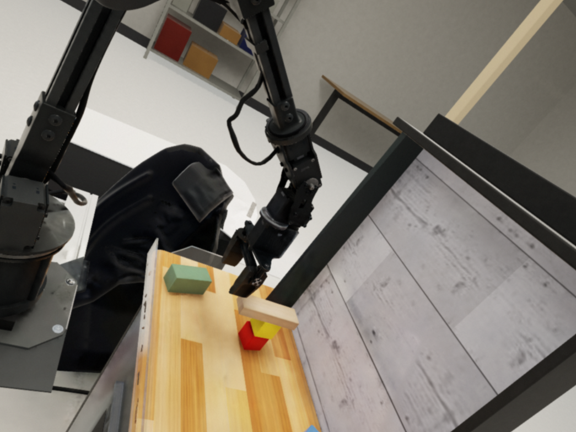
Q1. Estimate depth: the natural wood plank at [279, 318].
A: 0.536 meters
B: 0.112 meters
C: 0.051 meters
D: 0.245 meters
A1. A: 0.536 meters

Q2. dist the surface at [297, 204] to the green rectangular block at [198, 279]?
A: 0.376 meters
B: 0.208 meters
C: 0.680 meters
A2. B: 0.208 meters

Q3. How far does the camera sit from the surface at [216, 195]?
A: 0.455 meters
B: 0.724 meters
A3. B: 0.724 meters

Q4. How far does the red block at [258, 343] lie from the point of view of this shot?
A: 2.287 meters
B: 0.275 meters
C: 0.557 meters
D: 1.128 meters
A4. C: 0.557 meters

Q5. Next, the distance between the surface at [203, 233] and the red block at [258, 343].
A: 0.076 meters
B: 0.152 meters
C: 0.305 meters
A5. C: 0.305 meters

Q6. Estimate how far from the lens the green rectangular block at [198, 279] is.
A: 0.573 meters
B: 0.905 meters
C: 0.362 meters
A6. A: 0.573 meters

